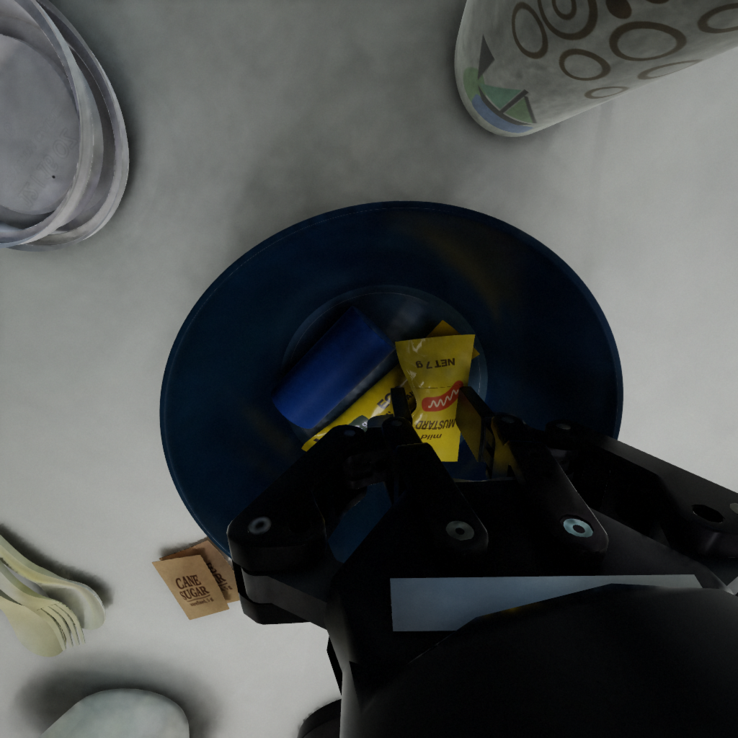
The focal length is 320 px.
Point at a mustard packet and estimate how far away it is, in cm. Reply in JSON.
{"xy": [432, 422], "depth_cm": 17.0}
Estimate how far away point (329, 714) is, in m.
0.28
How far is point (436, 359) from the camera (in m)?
0.16
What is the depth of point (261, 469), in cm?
16.4
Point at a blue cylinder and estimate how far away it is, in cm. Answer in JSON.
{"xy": [329, 385], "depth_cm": 15.1}
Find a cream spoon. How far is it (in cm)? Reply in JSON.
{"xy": [86, 599], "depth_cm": 23.3}
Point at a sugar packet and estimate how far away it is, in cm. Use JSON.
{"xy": [181, 581], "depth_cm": 22.0}
